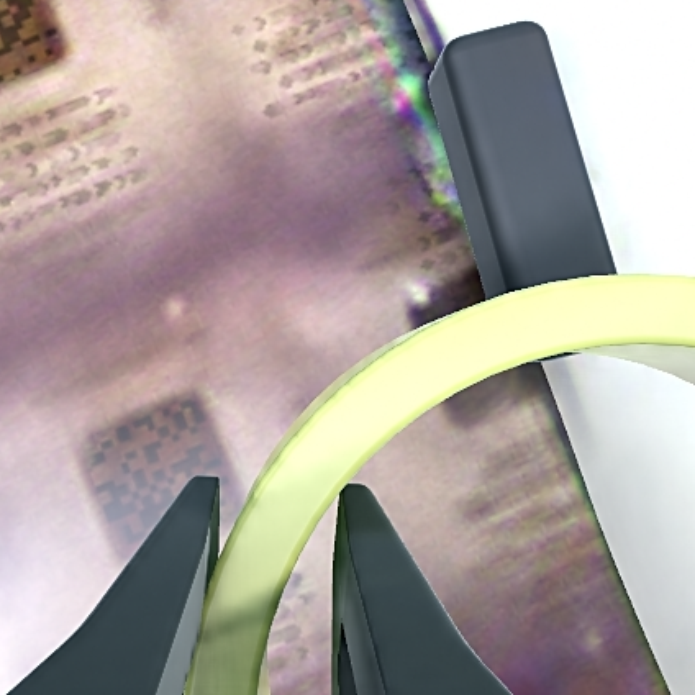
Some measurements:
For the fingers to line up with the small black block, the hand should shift 3.4 cm to the right.
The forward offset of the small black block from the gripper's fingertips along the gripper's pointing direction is 7.0 cm.
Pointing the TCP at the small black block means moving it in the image up.
